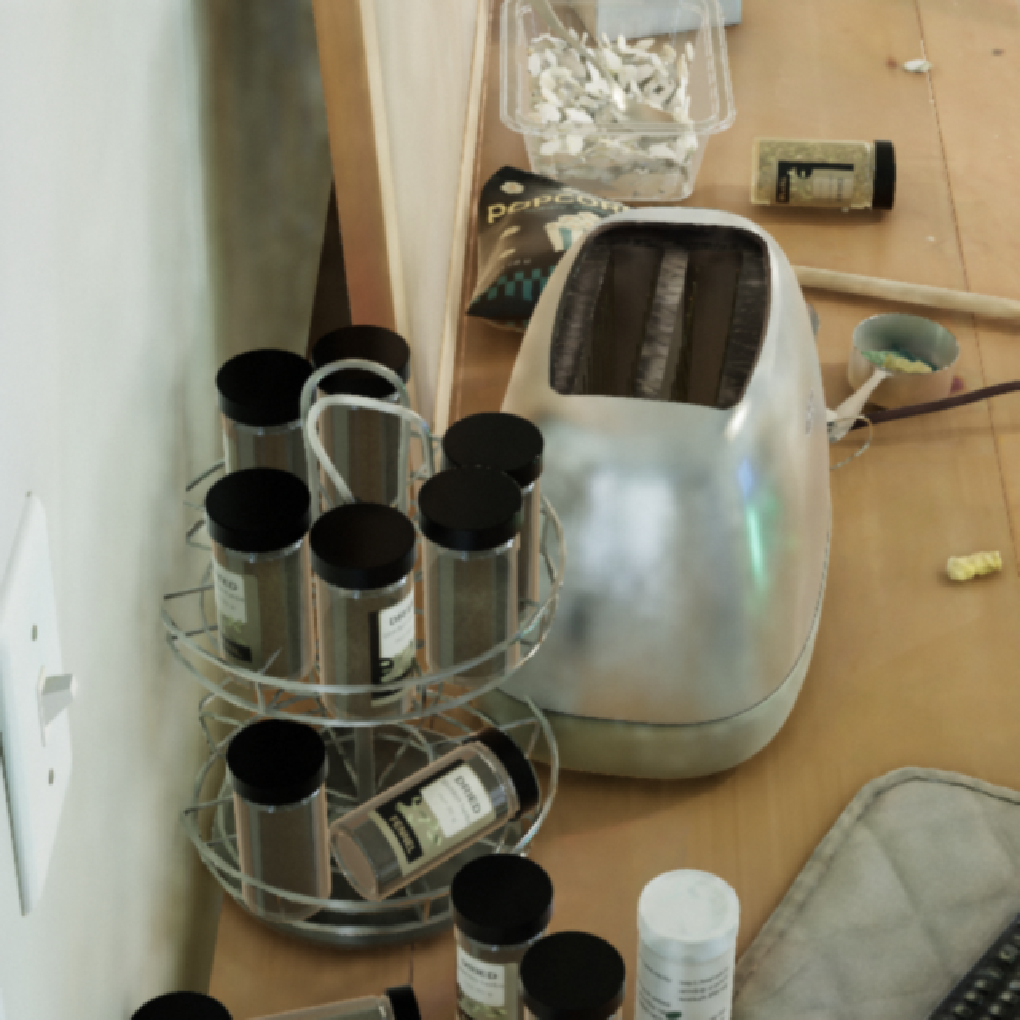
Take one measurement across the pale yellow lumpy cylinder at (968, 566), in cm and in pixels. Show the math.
Actual size ≈ 3.0 cm
Edge pixels: (945, 571), (1000, 560)
Size in the image = √((1000 - 945)² + (571 - 560)²) = 56 px
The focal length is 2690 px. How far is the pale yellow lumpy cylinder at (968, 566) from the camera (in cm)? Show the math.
Distance from the camera = focal length × actual size / size in the image = 2690 × 3.0 / 56 = 144.1 cm
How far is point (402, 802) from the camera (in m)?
1.165
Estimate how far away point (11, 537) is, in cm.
80.7
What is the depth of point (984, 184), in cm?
172.8
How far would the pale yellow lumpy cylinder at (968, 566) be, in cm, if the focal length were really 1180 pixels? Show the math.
Distance from the camera = focal length × actual size / size in the image = 1180 × 3.0 / 56 = 63.2 cm
